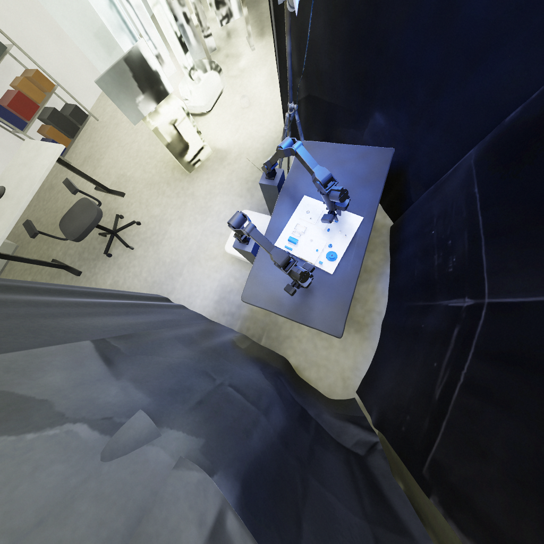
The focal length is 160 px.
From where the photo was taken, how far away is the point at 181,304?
6.145 feet

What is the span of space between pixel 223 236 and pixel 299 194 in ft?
3.961

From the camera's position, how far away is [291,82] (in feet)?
2.933

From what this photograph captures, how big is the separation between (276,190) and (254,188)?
40.74 inches

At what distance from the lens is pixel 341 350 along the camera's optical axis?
145.8 cm

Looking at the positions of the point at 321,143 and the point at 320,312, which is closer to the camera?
the point at 320,312

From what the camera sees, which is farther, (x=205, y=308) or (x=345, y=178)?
(x=205, y=308)

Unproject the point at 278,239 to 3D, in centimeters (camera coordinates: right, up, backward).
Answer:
(4.1, 20.0, -100.3)

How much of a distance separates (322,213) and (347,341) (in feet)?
3.826

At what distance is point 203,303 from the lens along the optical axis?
5.981 feet

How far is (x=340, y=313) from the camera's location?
0.845 m

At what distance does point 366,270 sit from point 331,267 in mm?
887

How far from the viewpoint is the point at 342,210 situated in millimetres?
802

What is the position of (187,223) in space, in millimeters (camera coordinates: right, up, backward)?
(-1110, 634, -2122)

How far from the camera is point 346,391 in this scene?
1383 millimetres

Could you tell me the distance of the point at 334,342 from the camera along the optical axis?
4.864ft

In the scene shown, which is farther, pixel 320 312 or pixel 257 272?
pixel 257 272
